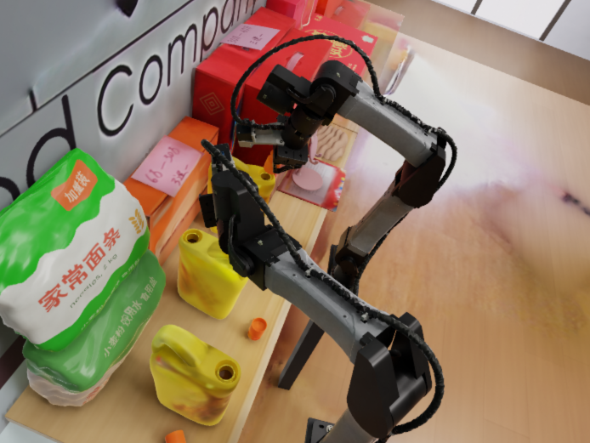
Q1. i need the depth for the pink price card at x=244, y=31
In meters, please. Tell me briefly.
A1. Around 1.10 meters.

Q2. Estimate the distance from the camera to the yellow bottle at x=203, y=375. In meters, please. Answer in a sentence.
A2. It's about 0.70 meters away.

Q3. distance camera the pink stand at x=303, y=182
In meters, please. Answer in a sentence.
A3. That's 1.32 meters.

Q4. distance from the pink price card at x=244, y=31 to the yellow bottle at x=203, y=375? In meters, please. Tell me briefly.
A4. roughly 0.82 meters

